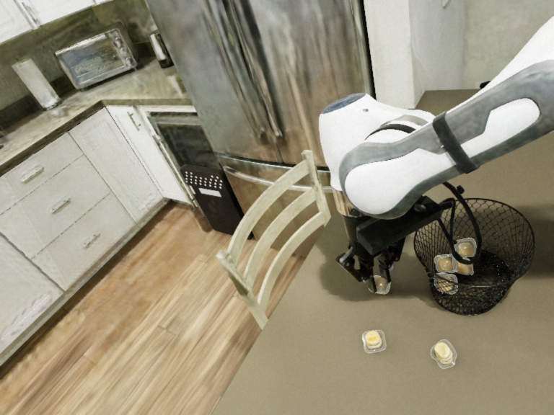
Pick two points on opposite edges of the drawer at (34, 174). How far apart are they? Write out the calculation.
Actual size ≈ 15.6 cm
Edges: (24, 160), (42, 184)
Size in the image = √((42 - 24)² + (184 - 160)²) = 30 px
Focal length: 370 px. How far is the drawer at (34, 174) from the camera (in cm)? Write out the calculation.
Depth = focal length × actual size / size in the image = 370 × 15.6 / 30 = 192.4 cm
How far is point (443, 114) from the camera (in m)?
0.367
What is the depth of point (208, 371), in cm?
171.5
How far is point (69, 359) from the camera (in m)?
2.012
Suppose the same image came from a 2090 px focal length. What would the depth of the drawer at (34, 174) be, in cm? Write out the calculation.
Depth = focal length × actual size / size in the image = 2090 × 15.6 / 30 = 1086.8 cm
